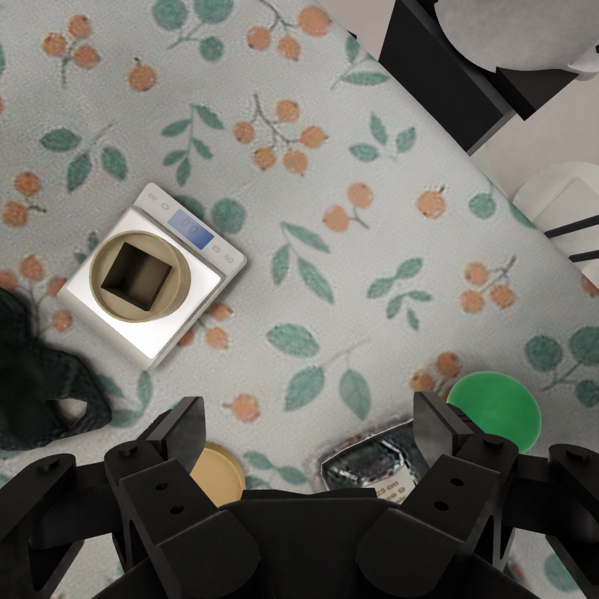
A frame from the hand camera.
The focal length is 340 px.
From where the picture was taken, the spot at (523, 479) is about 87 mm away.
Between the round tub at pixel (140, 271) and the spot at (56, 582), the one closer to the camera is the spot at (56, 582).
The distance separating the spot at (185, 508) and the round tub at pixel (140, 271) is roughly 241 mm.
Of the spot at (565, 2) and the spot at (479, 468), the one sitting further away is the spot at (565, 2).
